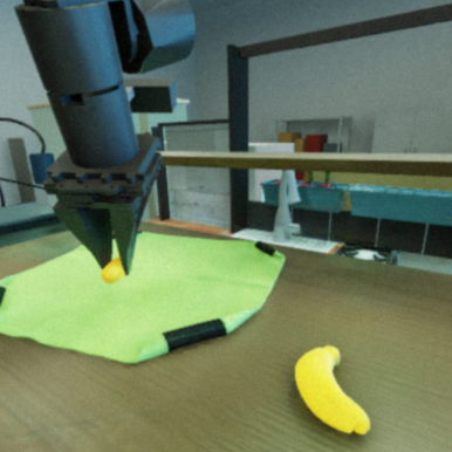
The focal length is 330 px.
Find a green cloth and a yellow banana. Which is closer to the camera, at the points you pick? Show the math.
Green cloth: pixel (117, 319), depth ≈ 28.8 cm
Yellow banana: pixel (344, 419), depth ≈ 16.8 cm
Compare the depths: 16.8 < 28.8
Closer to the camera: yellow banana
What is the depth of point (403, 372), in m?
0.218
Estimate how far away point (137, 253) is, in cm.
44.9
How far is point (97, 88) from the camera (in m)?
0.225
